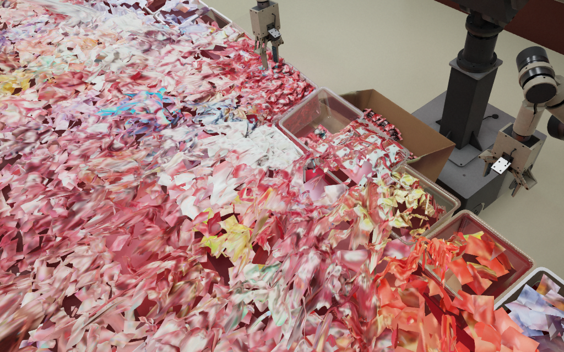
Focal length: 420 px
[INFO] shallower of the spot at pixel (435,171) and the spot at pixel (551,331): the spot at pixel (551,331)
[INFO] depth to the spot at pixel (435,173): 1.49 meters
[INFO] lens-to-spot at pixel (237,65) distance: 1.42 meters
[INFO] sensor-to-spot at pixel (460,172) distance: 1.74 meters
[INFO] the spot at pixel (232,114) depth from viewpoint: 1.28 meters
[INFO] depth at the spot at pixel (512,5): 1.13 meters
